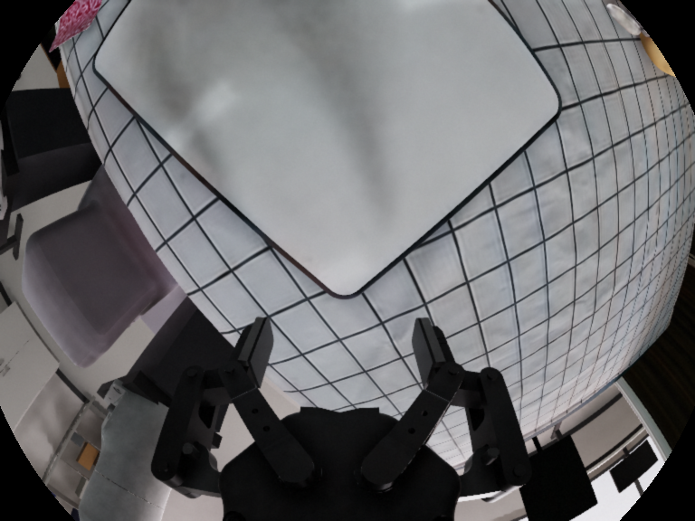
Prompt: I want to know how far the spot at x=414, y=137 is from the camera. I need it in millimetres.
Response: roughly 134 millimetres

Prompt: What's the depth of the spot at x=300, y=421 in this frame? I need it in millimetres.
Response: roughly 83 millimetres

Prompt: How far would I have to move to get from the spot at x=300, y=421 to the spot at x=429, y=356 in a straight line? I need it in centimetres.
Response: roughly 6.7 centimetres

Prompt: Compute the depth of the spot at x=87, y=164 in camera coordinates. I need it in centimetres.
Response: roughly 28.7 centimetres

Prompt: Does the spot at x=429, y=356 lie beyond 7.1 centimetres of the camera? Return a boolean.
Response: true

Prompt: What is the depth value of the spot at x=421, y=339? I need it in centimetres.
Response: roughly 13.1 centimetres

